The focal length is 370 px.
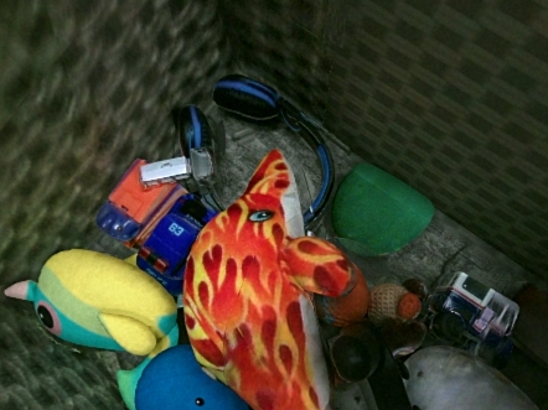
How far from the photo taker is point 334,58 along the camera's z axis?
0.990 feet

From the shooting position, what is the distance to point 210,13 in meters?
0.343

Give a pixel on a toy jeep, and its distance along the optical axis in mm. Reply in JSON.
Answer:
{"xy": [499, 314], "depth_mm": 312}

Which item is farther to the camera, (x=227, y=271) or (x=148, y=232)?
(x=148, y=232)

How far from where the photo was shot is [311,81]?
348mm

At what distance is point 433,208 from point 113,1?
0.319 metres

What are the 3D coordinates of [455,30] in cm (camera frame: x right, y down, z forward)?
(10.2, -9.7, 20.9)

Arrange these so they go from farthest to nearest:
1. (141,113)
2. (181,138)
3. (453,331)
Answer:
(181,138) → (141,113) → (453,331)

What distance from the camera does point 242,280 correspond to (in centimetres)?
25.8

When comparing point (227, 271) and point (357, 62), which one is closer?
point (227, 271)

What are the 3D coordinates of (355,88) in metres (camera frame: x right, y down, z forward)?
(0.068, -0.096, 0.313)

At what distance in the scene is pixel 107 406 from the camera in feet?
0.962

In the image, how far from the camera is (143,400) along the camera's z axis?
10.78 inches

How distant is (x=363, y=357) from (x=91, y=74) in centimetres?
27.9

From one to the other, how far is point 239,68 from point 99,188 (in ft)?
0.620

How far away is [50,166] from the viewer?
30.6 cm

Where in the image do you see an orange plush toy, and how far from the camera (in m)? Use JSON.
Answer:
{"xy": [229, 274], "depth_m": 0.260}

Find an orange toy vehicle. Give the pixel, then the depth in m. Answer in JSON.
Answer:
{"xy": [135, 198], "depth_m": 0.347}

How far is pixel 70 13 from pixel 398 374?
0.334 metres

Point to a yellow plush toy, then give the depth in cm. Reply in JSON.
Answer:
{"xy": [82, 305], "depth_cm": 29.8}

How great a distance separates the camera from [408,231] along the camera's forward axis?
0.362 metres

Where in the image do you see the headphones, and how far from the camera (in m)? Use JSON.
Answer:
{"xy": [239, 94], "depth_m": 0.367}
